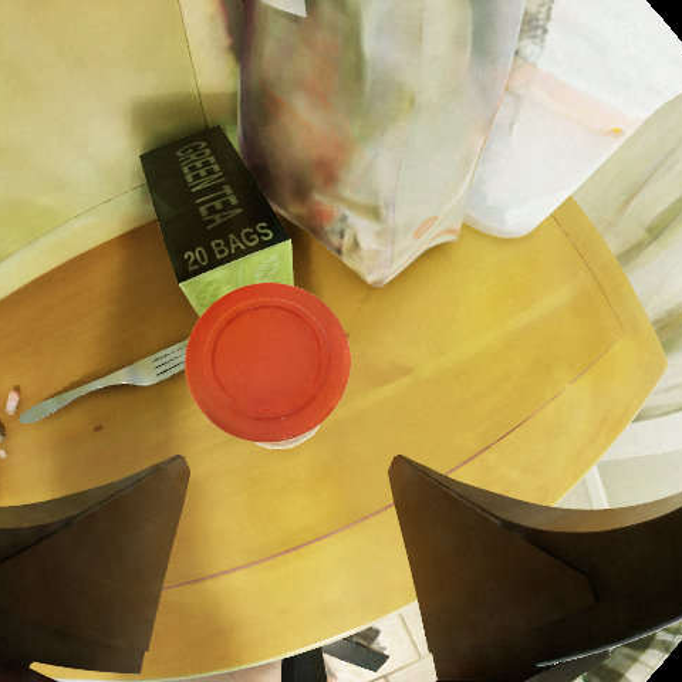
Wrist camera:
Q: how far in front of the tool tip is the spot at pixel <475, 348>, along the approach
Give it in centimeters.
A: Roughly 12.9 centimeters.
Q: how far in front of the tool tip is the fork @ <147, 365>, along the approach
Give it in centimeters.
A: Roughly 11.6 centimeters.
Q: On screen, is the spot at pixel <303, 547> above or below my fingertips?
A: Below.
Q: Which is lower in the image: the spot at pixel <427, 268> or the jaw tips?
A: The jaw tips.
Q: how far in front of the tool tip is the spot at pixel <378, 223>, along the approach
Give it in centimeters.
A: Roughly 13.4 centimeters.
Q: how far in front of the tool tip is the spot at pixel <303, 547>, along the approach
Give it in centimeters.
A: Roughly 1.2 centimeters.
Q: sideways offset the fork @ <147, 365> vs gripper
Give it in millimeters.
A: Left 109 millimeters.
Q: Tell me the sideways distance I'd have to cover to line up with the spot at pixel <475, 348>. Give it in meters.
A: Right 0.149 meters.
